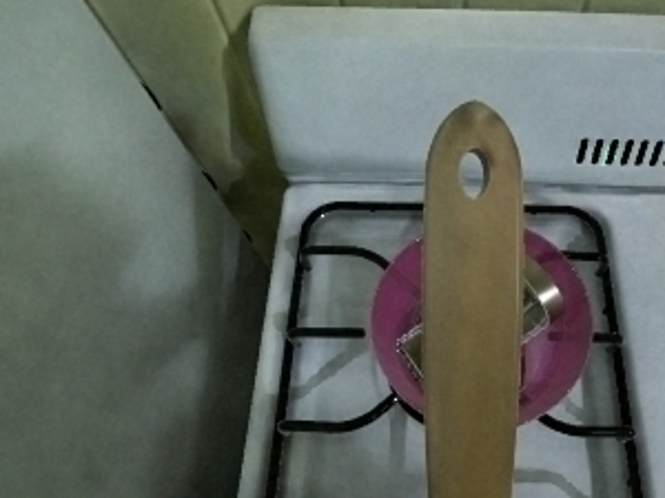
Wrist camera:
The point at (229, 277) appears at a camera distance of 44.1 centimeters.
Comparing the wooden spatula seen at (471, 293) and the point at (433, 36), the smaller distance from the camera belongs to the wooden spatula seen at (471, 293).
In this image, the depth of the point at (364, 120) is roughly 34.7 centimeters.
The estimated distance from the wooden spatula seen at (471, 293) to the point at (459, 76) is 24.4 centimeters.
